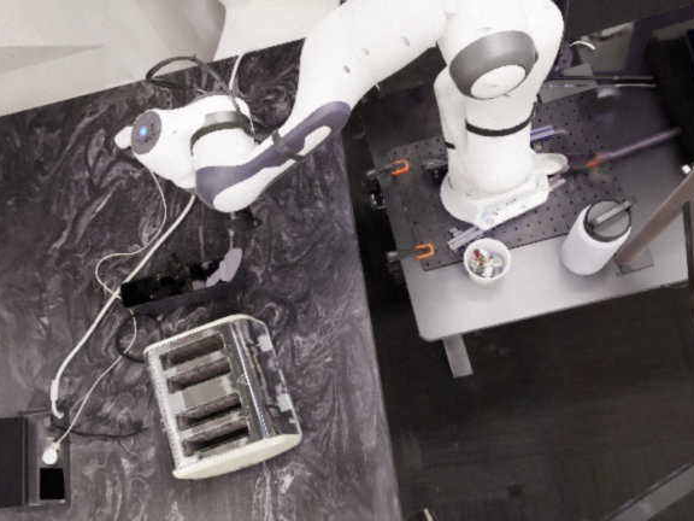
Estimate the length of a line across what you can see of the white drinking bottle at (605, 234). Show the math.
Real span ~ 8.8 cm
Endpoints: (577, 219), (621, 244)
Apparent span = sqrt((621 - 577)**2 + (244 - 219)**2) = 51 px
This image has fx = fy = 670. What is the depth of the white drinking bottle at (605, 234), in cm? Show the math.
Depth = focal length * real span / apparent span = 670 * 8.8 / 51 = 115.6 cm
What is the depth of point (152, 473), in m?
1.468
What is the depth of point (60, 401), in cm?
156.7
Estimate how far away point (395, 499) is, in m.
1.330
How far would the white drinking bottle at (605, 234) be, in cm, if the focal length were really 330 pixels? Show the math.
Depth = focal length * real span / apparent span = 330 * 8.8 / 51 = 56.9 cm
